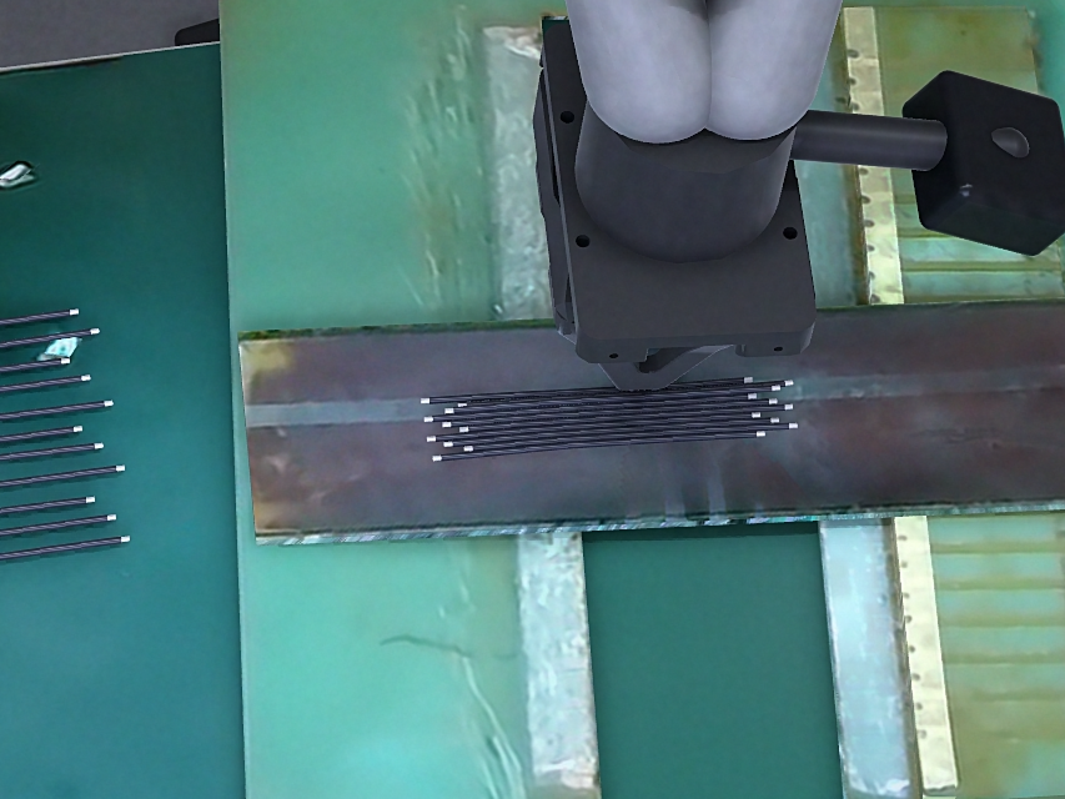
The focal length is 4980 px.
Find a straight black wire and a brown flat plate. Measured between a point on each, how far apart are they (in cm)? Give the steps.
Straight black wire: pixel (526, 443), depth ≈ 143.9 cm
Brown flat plate: pixel (900, 376), depth ≈ 146.3 cm
Difference across the image ≈ 11.1 cm
Depth difference = 146.3 - 143.9 = 2.4 cm
Distance = √(difference across the image² + depth difference²) = √(11.1² + 2.4²) = 11.4 cm
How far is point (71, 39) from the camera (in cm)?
215.7
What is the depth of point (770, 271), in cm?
134.7
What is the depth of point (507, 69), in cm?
151.3
